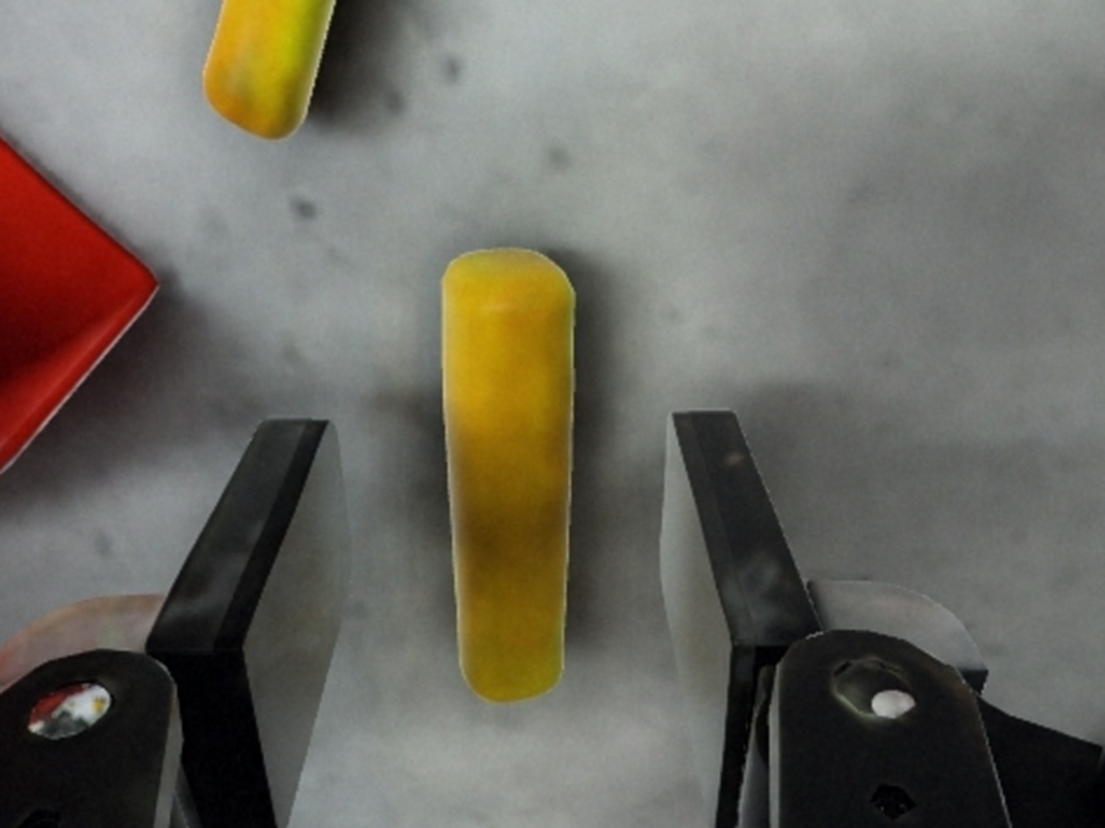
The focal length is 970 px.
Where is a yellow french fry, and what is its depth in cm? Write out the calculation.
Pixel: (495, 472)
Endpoints: (448, 474), (570, 474)
Size in the image = 570 - 448 = 122 px
Physical size: about 1.4 cm
Distance = focal length * physical size / size in the image = 970 * 1.4 / 122 = 11.1 cm
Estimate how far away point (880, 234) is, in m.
0.103
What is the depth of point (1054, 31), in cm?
9.4
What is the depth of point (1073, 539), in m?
0.122
